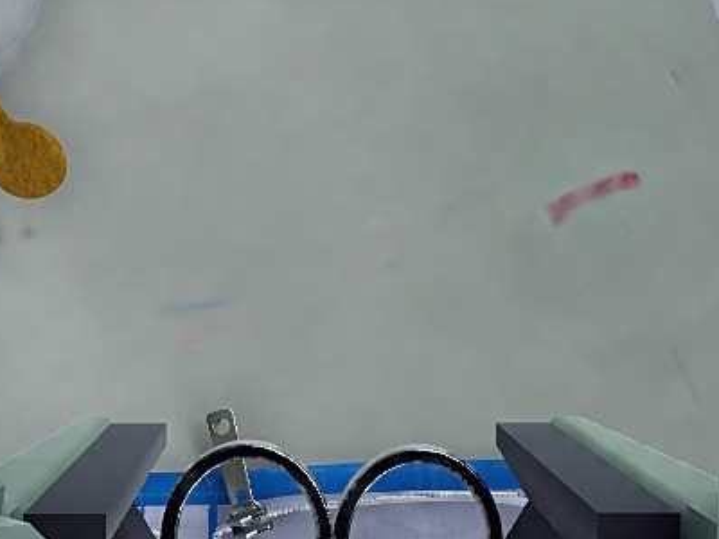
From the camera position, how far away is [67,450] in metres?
0.12

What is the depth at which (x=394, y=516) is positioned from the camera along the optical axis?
23.6cm

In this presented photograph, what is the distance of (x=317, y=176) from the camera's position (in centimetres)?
23.5

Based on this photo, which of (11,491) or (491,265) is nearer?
(11,491)

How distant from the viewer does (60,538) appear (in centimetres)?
9.7

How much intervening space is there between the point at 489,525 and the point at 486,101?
0.376 feet

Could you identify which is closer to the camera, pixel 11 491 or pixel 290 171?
pixel 11 491

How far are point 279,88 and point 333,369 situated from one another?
0.201 feet

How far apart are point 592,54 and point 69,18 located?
0.367 ft

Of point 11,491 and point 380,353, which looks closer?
point 11,491

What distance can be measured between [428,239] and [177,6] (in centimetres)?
7.3

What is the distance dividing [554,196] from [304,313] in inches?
2.33

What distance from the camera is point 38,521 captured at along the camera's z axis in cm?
9.7

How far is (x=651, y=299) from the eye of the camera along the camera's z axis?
0.24 meters

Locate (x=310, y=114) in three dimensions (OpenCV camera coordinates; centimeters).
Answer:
(-1.1, -3.3, 23.5)

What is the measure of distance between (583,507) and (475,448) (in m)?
0.14

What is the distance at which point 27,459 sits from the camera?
117mm

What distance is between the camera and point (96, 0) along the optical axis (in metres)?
0.23

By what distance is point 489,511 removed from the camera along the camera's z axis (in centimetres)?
14.7

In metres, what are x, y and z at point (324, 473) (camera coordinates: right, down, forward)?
(-0.008, 0.044, 0.235)

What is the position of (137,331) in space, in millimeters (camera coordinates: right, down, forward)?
(-48, 13, 234)
